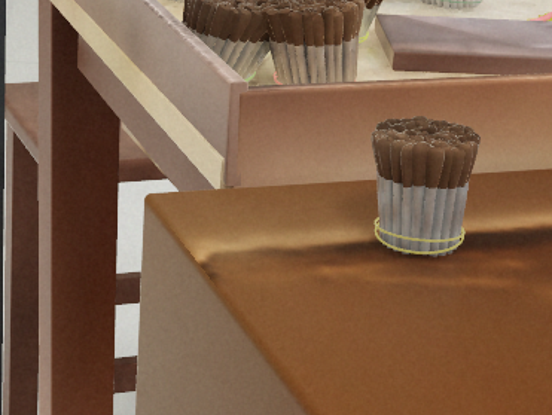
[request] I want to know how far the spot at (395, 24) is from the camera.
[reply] Maybe 1204 mm.
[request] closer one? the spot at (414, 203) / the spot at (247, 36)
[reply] The closer one is the spot at (414, 203).
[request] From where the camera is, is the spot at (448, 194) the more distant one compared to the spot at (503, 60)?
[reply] Nope
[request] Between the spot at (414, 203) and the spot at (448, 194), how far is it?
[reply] Approximately 18 mm.
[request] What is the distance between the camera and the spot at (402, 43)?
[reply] The depth is 1158 mm.
